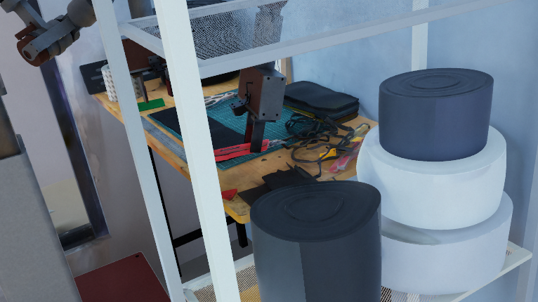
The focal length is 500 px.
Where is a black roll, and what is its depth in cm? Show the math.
Location: (314, 293)
Endpoints: (254, 262), (382, 260)
Size in the image = √((382 - 254)² + (262 - 260)²) = 128 px
Real size ≈ 19.3 cm
Distance = focal length × real size / size in the image = 500 × 19.3 / 128 = 75.4 cm
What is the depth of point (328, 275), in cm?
69.4
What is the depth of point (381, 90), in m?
0.825
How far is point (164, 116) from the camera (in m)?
1.354
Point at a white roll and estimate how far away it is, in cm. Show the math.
Location: (472, 195)
Endpoints: (357, 176), (504, 178)
Size in the image = √((504 - 357)² + (178 - 176)²) = 147 px
Real size ≈ 23.9 cm
Distance = focal length × real size / size in the image = 500 × 23.9 / 147 = 81.3 cm
